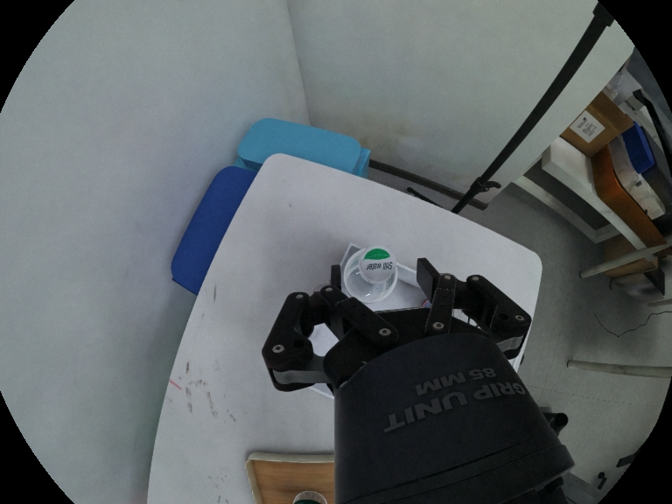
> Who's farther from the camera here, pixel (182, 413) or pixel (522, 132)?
pixel (182, 413)
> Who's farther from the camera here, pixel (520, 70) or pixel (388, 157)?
pixel (388, 157)
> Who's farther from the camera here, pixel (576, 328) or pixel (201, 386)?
pixel (576, 328)
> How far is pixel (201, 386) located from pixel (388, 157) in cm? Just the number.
95.6
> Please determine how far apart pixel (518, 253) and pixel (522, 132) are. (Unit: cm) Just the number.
22.4
